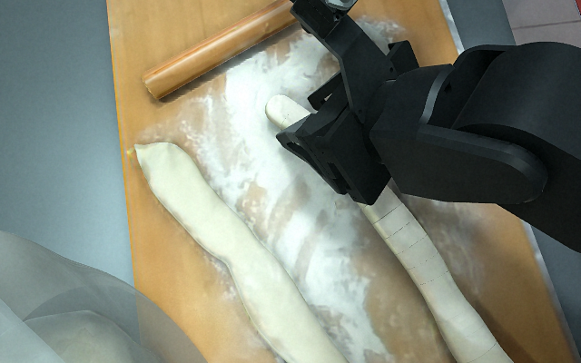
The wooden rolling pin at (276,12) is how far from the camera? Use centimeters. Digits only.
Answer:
32.3
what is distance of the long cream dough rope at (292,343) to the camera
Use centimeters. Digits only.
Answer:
25.4
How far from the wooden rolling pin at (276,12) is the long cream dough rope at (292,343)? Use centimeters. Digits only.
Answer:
28.6
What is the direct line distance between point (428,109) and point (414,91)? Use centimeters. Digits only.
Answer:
1.5
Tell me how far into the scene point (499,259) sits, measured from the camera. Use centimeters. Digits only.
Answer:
29.4
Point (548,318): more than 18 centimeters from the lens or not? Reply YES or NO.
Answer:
YES
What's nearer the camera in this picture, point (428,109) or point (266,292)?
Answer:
point (428,109)
